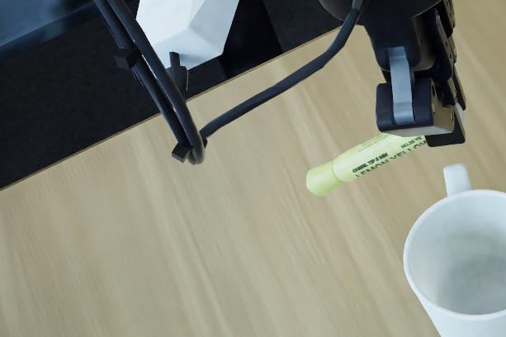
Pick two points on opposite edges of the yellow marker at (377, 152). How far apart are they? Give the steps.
Actual size: about 1.7 cm
Edge pixels: (370, 138), (383, 164)
Size in the image = sqrt((383 - 370)^2 + (164 - 138)^2) = 29 px
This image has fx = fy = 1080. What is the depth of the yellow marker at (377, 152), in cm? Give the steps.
Depth = focal length * actual size / size in the image = 1080 * 1.7 / 29 = 63.3 cm
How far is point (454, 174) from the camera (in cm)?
73.3
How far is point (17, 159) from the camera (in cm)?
192.3
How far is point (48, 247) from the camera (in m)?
0.876
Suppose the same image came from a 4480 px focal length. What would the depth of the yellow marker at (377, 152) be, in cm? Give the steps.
Depth = focal length * actual size / size in the image = 4480 * 1.7 / 29 = 262.6 cm
